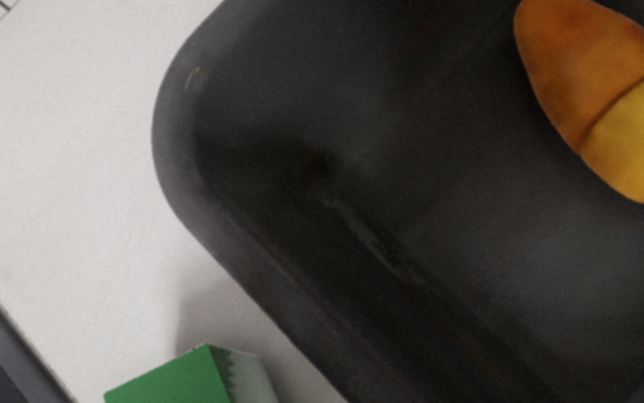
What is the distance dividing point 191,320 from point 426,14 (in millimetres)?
126

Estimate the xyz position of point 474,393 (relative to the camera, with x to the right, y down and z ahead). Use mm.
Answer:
(42, 53, 251)

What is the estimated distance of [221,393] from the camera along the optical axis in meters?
0.185

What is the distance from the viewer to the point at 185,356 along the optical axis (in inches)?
7.43

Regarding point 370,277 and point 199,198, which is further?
point 370,277

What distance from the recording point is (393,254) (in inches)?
11.12

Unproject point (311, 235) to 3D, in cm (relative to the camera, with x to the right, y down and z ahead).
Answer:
(-0.3, 1.0, 26.7)

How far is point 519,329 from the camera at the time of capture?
26.9cm

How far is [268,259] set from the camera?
0.225 metres

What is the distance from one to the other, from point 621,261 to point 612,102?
0.051 metres

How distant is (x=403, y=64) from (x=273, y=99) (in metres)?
0.049

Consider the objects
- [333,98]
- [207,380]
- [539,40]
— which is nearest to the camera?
[207,380]

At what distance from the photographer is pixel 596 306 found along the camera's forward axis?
10.46 inches

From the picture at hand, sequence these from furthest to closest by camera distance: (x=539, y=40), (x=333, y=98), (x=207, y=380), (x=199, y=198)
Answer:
(x=333, y=98), (x=539, y=40), (x=199, y=198), (x=207, y=380)

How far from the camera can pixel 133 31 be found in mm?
254

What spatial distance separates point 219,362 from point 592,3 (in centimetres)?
15.1

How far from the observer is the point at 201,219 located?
0.754ft

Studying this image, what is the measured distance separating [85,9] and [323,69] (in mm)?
71

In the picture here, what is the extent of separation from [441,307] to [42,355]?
11.7 centimetres

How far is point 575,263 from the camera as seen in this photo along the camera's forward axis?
0.270 meters

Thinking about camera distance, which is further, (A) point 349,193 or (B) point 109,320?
(A) point 349,193

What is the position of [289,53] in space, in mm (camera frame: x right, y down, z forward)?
(-9, -42, 261)
